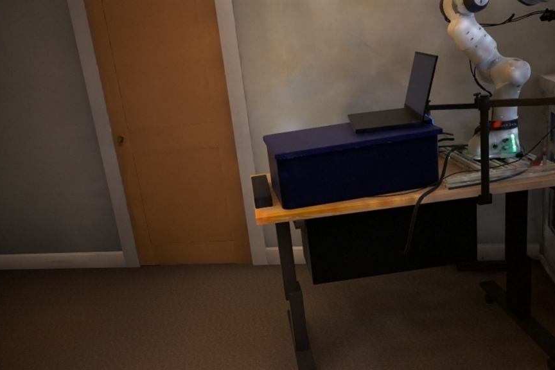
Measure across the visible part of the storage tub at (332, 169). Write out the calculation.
Physical span ≈ 64.0 cm
Opposite edges: (270, 173), (438, 147)
Apparent span = sqrt((438 - 270)^2 + (173 - 147)^2) = 170 px
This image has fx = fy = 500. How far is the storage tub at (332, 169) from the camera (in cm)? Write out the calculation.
Depth = focal length * physical span / apparent span = 500 * 64.0 / 170 = 188.2 cm
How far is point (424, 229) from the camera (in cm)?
207.1
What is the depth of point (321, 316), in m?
2.726
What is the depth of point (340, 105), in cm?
300.4
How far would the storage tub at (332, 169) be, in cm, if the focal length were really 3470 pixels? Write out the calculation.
Depth = focal length * physical span / apparent span = 3470 * 64.0 / 170 = 1306.4 cm
